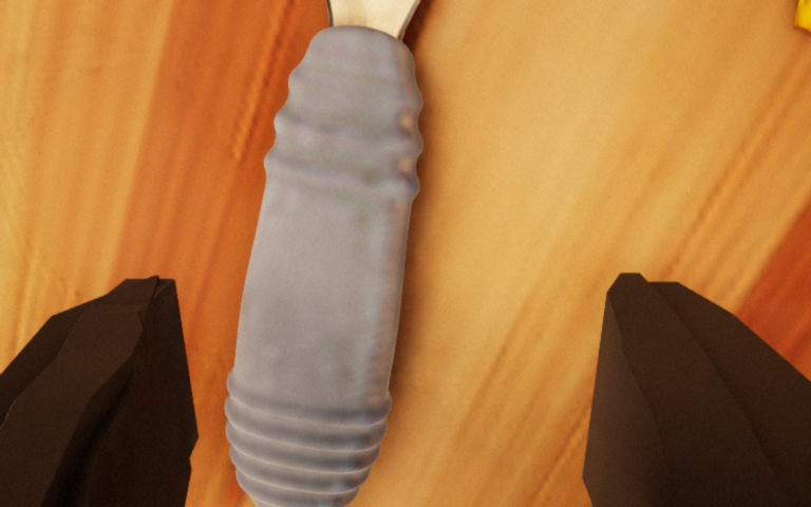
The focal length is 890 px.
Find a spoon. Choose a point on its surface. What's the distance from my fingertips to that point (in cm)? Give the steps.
Where the fingertips would meet: pixel (386, 360), depth ≈ 9.3 cm
Spoon: pixel (320, 185), depth ≈ 10.9 cm
Forward = object depth - fingertip depth = 10.9 - 9.3 = 1.6 cm
Right of the fingertips ≈ -0.8 cm
Down from the fingertips ≈ -1.9 cm
Straight-line distance = sqrt(forward^2 + right^2 + down^2) = sqrt(1.6^2 + (-0.8)^2 + (-1.9)^2) = 2.6 cm
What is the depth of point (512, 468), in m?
0.150
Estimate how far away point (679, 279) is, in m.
0.132
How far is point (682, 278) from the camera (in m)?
0.132
